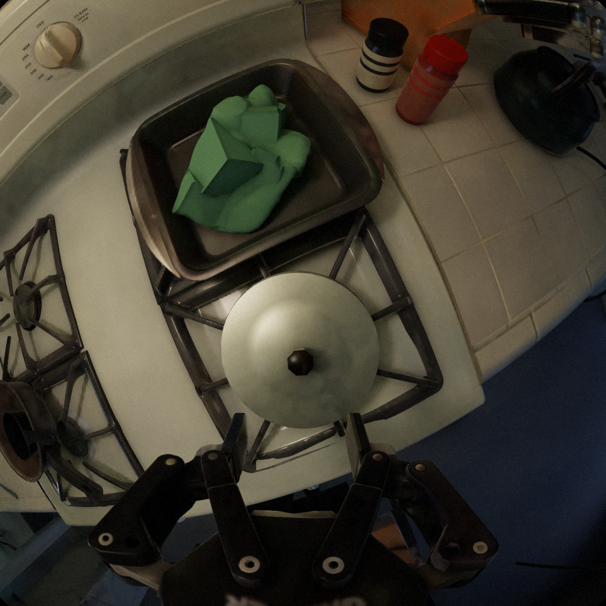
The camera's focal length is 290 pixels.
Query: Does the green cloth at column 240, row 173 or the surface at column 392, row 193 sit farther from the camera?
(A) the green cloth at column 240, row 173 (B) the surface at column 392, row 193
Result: B
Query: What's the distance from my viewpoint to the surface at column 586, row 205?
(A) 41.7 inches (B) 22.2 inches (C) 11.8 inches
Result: C
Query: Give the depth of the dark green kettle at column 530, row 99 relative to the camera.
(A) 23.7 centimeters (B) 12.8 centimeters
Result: A
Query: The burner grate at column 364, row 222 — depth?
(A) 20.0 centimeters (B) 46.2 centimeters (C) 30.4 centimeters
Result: C
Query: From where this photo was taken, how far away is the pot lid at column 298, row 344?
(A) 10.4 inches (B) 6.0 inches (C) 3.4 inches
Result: A
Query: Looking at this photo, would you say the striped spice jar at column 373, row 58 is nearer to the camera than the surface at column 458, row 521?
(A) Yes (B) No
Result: B
